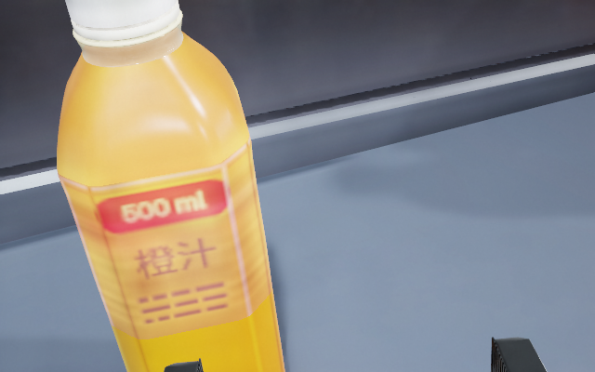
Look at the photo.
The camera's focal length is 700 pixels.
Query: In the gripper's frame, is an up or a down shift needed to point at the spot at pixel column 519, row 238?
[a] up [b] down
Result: b
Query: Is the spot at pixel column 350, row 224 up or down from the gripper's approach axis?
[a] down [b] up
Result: a
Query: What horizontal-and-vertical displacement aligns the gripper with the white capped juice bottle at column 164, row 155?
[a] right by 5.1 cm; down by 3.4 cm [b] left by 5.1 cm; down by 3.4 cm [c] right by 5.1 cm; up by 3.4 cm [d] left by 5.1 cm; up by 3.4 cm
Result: d
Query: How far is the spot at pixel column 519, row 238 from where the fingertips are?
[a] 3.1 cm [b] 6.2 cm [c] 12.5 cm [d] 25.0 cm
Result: d
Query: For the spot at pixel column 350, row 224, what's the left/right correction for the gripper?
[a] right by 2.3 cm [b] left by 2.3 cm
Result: a
